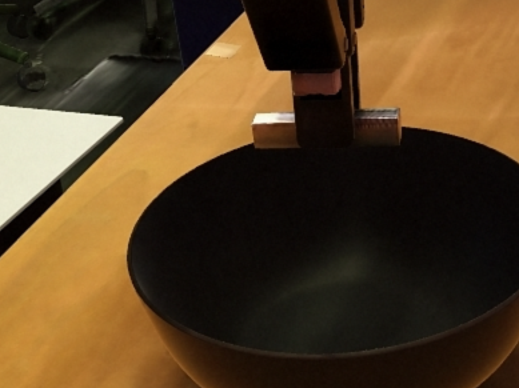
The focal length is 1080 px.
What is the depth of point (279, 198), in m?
0.513
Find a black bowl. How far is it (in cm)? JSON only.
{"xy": [320, 314], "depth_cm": 49.1}
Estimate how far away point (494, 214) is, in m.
0.468
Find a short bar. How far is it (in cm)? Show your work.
Position in the image: (383, 130)
Endpoints: (354, 127), (401, 127)
Size in the image = 401 - 354 = 47 px
Real size ~ 1.7 cm
Depth = focal length * real size / size in the image = 1080 * 1.7 / 47 = 39.1 cm
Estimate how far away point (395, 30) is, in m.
0.747
